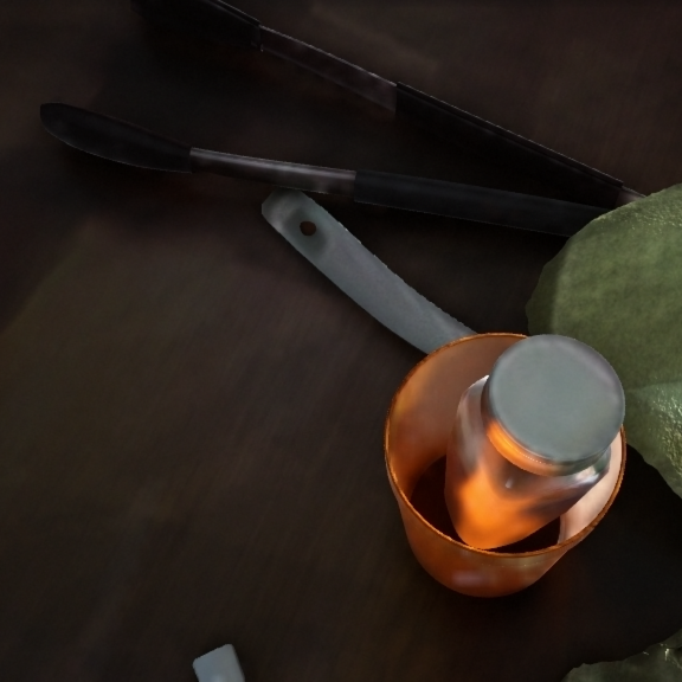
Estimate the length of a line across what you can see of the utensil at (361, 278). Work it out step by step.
Real size ~ 2.1 cm
Opposite edges: (348, 296), (378, 259)
Apparent size = sqrt((378 - 348)**2 + (296 - 259)**2) = 48 px
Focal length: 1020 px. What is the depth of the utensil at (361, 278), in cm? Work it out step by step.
Depth = focal length * real size / apparent size = 1020 * 2.1 / 48 = 44.6 cm
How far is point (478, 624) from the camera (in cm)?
38.3
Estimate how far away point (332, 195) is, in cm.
47.2
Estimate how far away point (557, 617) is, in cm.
38.4
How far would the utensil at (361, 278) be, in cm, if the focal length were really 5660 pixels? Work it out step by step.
Depth = focal length * real size / apparent size = 5660 * 2.1 / 48 = 247.6 cm
